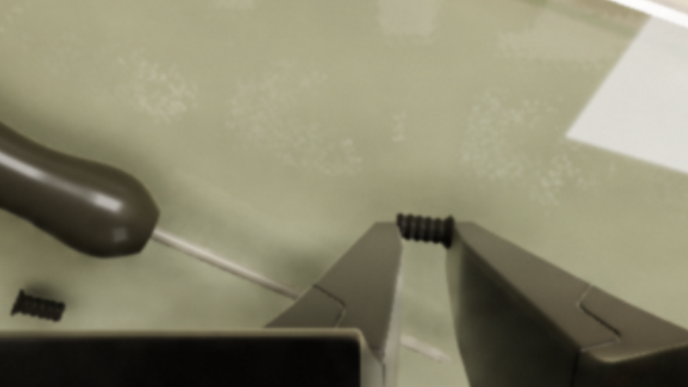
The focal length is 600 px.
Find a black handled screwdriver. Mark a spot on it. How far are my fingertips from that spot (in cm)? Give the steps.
Where the fingertips would meet: pixel (415, 249), depth ≈ 11.1 cm
Black handled screwdriver: pixel (118, 217), depth ≈ 10.0 cm
Forward = object depth − fingertip depth = 10.0 − 11.1 = -1.1 cm
Right of the fingertips ≈ -5.1 cm
Down from the fingertips ≈ -0.6 cm
Straight-line distance = √(forward² + right² + down²) = √((-1.1)² + (-5.1)² + (-0.6)²) = 5.3 cm
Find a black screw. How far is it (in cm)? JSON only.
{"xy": [431, 229], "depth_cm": 10.4}
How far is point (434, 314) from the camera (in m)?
0.141
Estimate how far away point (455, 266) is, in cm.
10.0
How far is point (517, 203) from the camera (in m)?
0.117
